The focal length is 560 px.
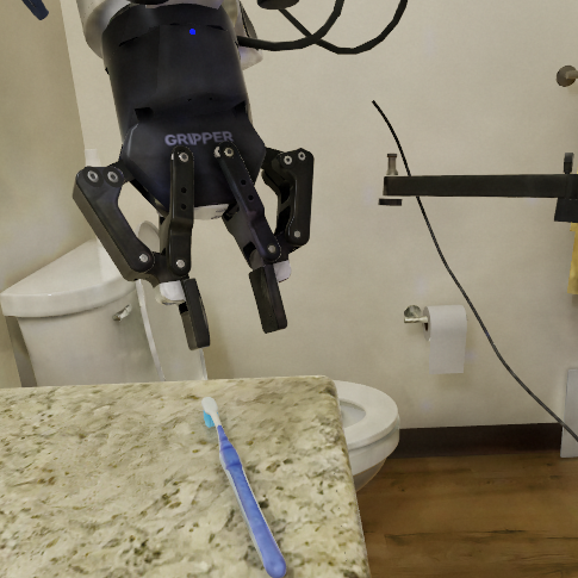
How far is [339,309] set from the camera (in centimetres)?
165.6

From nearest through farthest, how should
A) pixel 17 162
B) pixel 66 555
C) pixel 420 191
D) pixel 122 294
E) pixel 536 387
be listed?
pixel 66 555 < pixel 420 191 < pixel 122 294 < pixel 17 162 < pixel 536 387

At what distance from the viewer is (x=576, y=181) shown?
2.074 feet

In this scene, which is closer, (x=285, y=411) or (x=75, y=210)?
(x=285, y=411)

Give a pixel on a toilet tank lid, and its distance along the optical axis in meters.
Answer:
(51, 287), 0.964 meters

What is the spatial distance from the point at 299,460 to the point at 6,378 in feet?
2.77

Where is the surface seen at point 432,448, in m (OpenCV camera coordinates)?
(0.459, 0.515, 1.789)

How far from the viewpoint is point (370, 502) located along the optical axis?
158.3 centimetres

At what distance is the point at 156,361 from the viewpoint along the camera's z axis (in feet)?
3.43

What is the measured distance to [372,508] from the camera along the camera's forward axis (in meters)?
1.56

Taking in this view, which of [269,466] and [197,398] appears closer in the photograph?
[269,466]

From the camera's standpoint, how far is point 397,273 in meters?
1.63

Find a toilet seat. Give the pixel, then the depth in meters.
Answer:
(371,433), 1.149 meters

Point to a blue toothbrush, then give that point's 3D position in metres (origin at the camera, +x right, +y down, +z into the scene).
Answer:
[241,492], at (-0.028, 0.119, 0.320)

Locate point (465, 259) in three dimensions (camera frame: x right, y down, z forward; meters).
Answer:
(0.497, -0.081, 1.616)

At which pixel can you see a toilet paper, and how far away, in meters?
(445, 321), 1.555 meters

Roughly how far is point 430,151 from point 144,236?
0.81 meters

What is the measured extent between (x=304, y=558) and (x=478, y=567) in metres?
1.26

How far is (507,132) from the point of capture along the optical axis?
4.989 feet

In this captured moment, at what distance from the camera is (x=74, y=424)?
0.42 metres

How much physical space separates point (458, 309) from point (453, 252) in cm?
16.4
